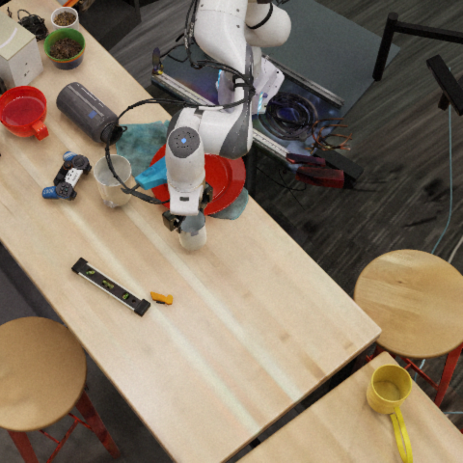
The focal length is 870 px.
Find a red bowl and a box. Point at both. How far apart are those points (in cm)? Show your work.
Red bowl: pixel (17, 109), depth ≈ 244.1 cm
Box: pixel (19, 44), depth ≈ 240.8 cm
Difference across the image ≈ 17.4 cm
Depth difference = 244.1 - 240.8 = 3.3 cm
Total distance = √(difference across the image² + depth difference²) = √(17.4² + 3.3²) = 17.7 cm
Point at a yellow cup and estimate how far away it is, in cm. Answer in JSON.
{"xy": [385, 379], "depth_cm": 203.3}
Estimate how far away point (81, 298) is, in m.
2.19
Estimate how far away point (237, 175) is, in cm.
231.1
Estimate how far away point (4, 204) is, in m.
2.34
